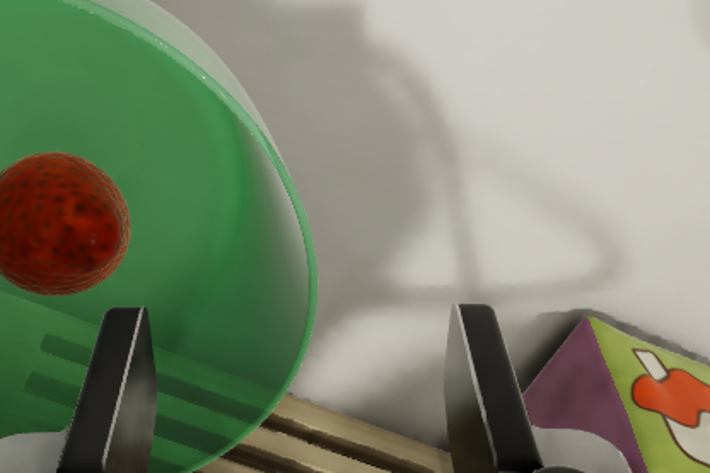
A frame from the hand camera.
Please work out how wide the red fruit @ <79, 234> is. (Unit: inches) approx. 1.7 inches
